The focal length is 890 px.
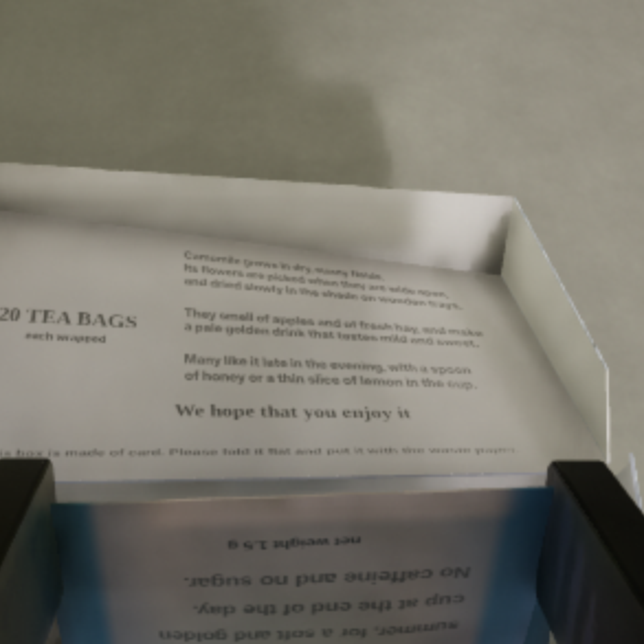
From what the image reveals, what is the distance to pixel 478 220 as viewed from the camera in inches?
8.44

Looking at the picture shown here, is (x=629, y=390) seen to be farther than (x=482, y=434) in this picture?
Yes

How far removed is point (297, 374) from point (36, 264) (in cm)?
6.4

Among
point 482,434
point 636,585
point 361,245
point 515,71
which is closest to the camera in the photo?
point 636,585

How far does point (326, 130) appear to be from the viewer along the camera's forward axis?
11.73 inches

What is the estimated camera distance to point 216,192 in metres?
0.204

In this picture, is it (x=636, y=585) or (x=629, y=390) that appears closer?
(x=636, y=585)

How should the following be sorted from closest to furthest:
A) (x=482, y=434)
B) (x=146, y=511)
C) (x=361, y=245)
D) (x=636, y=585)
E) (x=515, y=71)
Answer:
(x=636, y=585) < (x=146, y=511) < (x=482, y=434) < (x=361, y=245) < (x=515, y=71)

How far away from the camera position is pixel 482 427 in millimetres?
172

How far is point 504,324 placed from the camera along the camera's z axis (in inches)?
7.97

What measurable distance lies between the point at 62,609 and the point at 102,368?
0.061m

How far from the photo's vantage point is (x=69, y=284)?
19.1cm

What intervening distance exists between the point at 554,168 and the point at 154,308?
160 millimetres

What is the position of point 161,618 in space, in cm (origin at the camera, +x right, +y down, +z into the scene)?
(-2.3, 4.2, 12.5)

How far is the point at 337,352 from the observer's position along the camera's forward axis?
0.186 meters

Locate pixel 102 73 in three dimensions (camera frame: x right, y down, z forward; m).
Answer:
(-0.077, -0.087, 0.306)

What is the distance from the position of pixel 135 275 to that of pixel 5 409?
0.044 metres

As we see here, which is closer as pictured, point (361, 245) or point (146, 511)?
point (146, 511)

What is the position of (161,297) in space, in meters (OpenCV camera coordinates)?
(-0.035, -0.005, 0.192)

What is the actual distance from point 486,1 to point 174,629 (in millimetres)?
269

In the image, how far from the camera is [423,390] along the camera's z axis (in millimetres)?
180

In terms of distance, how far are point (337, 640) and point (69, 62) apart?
24.3cm

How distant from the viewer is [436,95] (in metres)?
0.306
